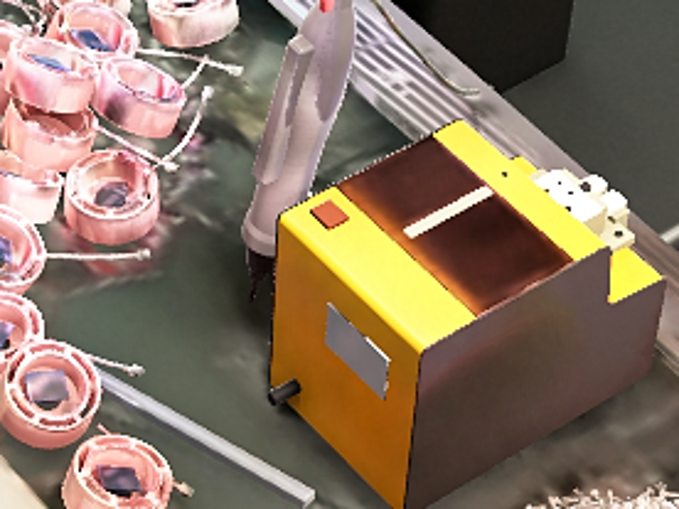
How much extra distance from the camera does pixel [628, 3] have compared with the pink housing @ [87, 497]? Answer: 0.97 m
Could you estimate how far the yellow screw feeder @ [394, 347] is from the camera? Answer: 1.39 m
How far does pixel [498, 77] lie from the point of view of this shot? Answer: 2.30 m
Compare pixel [508, 43] with pixel [365, 446]: which one is closer to the camera? Answer: pixel [365, 446]
How far away does the grey electric screwdriver @ [289, 158] sit from the point where this was shot? Answer: 1.46 m
